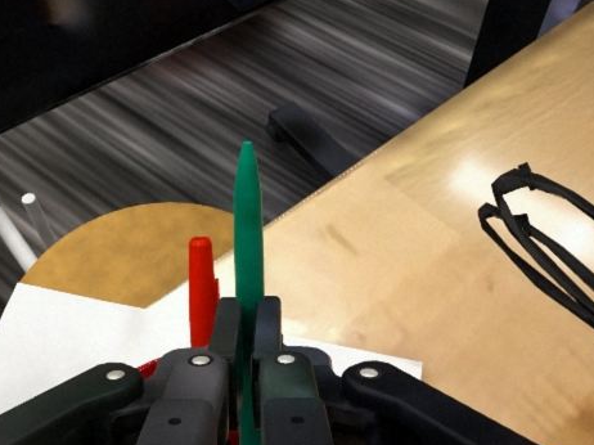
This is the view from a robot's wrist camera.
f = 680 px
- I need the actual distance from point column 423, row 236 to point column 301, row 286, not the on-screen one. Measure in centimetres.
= 7.6
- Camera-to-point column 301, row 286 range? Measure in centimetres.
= 36.0
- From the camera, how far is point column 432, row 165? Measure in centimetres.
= 41.3
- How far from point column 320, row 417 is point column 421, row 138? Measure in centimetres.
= 32.0
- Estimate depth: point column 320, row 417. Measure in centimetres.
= 12.6
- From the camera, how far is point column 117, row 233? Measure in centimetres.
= 77.0
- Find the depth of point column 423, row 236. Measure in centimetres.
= 38.1
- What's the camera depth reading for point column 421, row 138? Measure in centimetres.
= 42.5
